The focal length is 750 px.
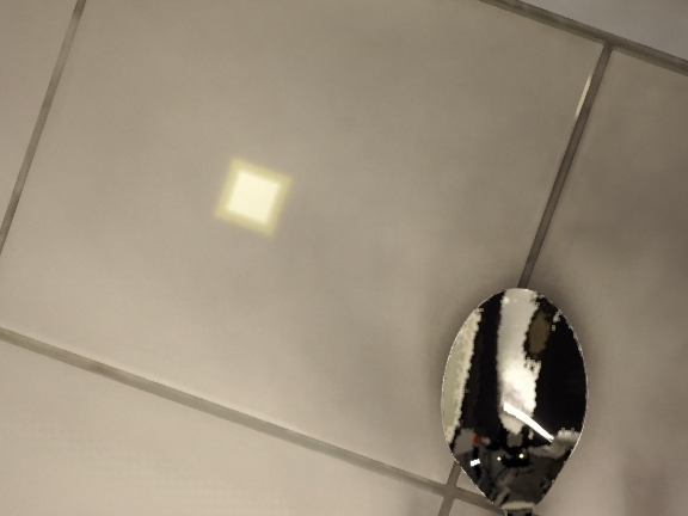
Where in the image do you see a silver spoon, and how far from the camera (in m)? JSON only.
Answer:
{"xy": [532, 343], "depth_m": 0.151}

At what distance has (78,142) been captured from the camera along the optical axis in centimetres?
16.4

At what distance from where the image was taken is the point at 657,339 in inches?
6.35

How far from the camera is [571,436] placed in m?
0.155

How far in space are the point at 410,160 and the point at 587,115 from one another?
40 mm

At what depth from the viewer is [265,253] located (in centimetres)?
16.3

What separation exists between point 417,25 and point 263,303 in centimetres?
6.9

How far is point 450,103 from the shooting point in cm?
16.1

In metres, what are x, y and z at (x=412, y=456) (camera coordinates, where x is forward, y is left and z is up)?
(0.163, -0.015, -0.044)

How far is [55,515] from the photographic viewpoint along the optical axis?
6.52 inches

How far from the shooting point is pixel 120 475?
16.5cm

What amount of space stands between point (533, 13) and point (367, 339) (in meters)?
0.079

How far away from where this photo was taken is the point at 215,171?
0.163 meters

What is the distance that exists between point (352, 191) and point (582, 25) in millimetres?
61

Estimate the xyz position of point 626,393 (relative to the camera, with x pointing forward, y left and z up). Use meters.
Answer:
(0.162, -0.062, -0.030)
